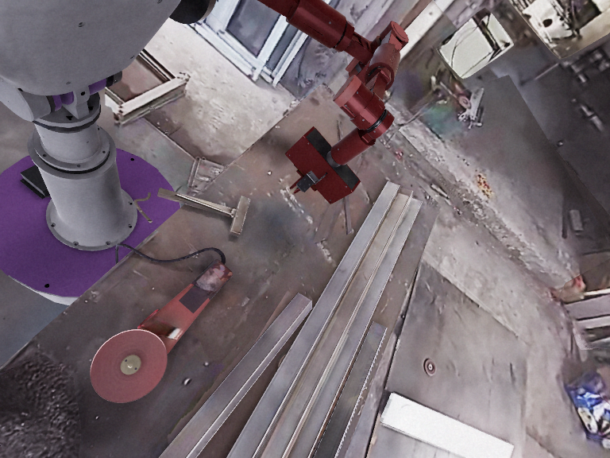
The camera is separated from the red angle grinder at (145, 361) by forty-nine centimetres.
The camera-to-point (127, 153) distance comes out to one hundred fourteen centimetres.
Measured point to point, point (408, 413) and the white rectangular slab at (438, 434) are twenty-five centimetres apart.
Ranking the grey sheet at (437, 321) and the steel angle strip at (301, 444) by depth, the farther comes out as the grey sheet.
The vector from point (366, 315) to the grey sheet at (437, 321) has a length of one hundred forty-nine centimetres.
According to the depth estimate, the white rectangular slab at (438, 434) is one hundred seventy centimetres from the camera.
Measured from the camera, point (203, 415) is fifty-six centimetres away.
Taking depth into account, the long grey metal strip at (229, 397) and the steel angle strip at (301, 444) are nineteen centimetres apart.
